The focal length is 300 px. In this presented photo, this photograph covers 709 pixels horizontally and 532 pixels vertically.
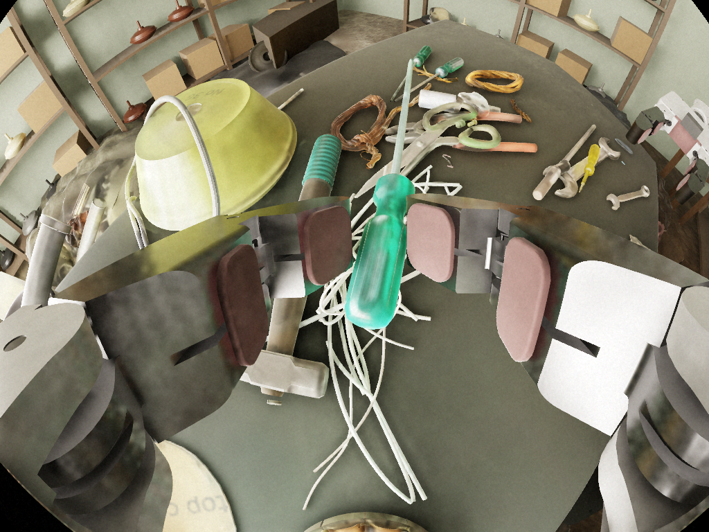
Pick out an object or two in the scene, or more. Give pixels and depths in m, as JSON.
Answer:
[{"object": "large green screwdriver", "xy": [382, 263], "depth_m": 0.131}, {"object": "lump hammer", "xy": [275, 376], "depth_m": 0.208}, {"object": "green handled scissors", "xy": [427, 137], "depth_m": 0.328}, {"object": "short smooth cylinder", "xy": [427, 100], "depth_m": 0.363}]

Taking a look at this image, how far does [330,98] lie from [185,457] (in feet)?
1.62

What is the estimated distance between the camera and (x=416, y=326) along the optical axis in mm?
250

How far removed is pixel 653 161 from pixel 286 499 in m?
0.78

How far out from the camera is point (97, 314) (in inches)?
1.46

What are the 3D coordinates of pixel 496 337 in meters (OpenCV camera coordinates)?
(0.128, 0.064, 0.241)

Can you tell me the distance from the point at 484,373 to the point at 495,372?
0.01m

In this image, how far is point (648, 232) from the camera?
279mm

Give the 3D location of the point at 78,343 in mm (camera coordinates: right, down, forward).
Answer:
(-37, 10, 26)

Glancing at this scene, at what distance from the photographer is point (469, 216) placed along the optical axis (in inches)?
3.89

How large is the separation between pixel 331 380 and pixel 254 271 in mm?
183

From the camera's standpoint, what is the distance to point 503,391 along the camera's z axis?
0.22 metres

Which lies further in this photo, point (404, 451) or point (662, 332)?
point (404, 451)

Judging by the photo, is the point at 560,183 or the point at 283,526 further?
the point at 560,183

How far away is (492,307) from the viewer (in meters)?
0.25

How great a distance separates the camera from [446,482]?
0.19 m

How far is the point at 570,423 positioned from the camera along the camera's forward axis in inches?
7.75

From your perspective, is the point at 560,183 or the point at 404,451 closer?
the point at 404,451
